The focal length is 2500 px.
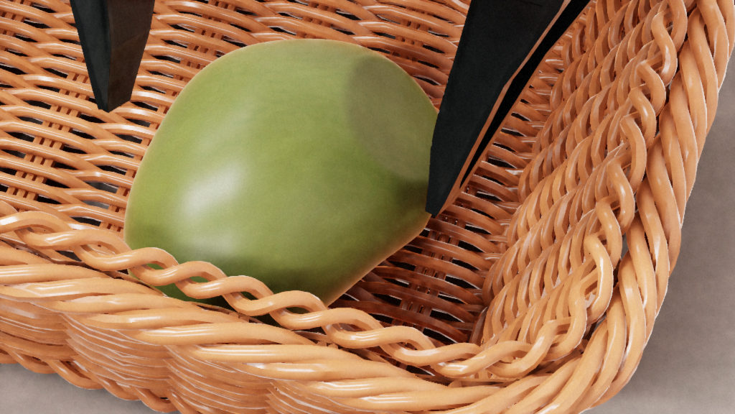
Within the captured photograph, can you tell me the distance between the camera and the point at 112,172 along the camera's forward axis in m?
0.574

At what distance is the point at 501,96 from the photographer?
0.502m

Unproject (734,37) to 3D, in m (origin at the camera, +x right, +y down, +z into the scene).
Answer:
(0.080, -0.037, 0.544)

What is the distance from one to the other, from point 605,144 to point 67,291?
5.13 inches

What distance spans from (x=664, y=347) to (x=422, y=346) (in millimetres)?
102

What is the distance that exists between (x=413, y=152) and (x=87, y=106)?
90 mm

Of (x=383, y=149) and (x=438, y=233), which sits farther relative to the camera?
(x=438, y=233)

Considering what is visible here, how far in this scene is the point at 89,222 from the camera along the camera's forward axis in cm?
57.7

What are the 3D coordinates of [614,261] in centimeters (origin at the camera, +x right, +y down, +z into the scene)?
(4.9, 1.1, 49.9)

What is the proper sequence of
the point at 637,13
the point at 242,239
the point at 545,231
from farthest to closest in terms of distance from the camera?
the point at 637,13, the point at 545,231, the point at 242,239

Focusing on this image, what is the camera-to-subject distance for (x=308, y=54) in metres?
0.538

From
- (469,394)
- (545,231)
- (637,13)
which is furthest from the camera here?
(637,13)

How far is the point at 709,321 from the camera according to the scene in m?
0.573

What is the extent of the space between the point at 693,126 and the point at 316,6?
0.416ft

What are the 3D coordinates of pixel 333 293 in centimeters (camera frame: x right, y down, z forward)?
(-0.7, 1.8, 52.4)

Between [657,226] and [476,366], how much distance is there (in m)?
0.052

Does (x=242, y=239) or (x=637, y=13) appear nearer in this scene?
(x=242, y=239)

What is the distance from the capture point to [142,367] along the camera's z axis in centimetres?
53.0

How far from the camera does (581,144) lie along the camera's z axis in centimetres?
55.6

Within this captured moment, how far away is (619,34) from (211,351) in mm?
150

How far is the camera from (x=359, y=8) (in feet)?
2.014

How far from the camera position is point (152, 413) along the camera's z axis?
0.545 meters

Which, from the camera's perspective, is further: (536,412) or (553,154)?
(553,154)
